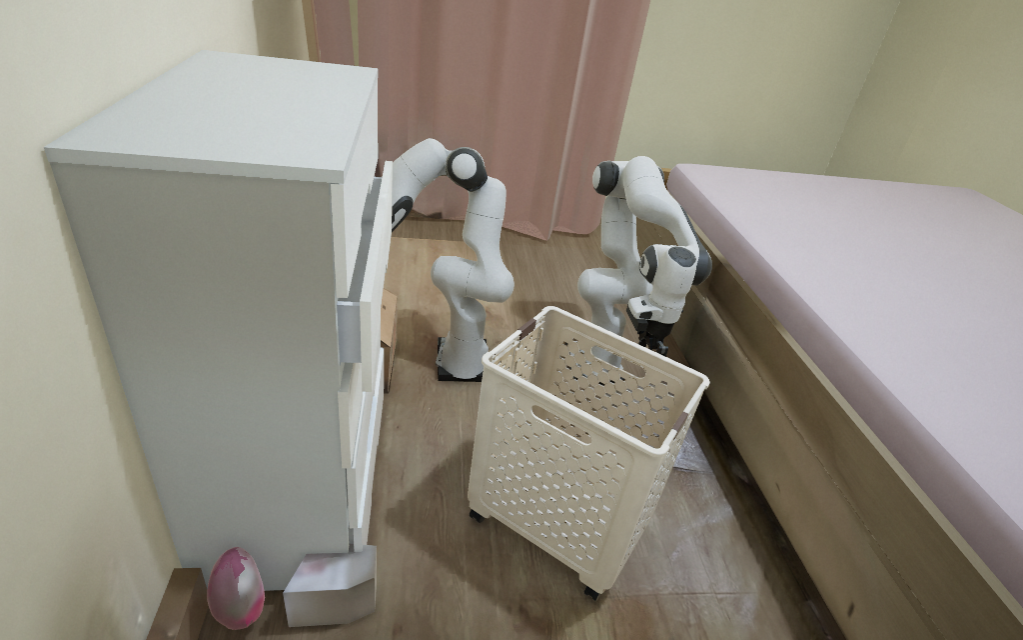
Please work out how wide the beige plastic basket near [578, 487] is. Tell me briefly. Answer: 17 inches
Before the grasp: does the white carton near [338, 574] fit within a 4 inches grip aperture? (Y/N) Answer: N.
